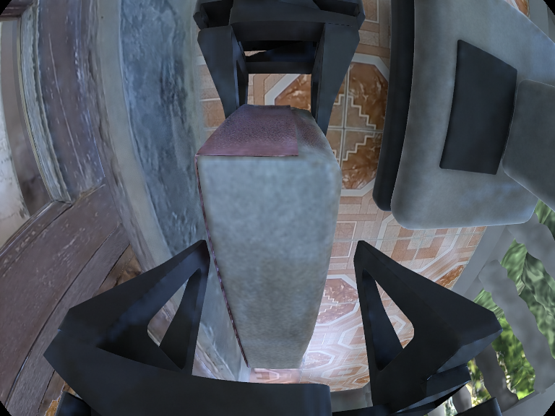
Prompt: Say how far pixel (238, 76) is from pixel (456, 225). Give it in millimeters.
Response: 449

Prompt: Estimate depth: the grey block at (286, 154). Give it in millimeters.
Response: 65

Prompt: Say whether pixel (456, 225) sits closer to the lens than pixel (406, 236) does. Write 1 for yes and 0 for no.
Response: 1

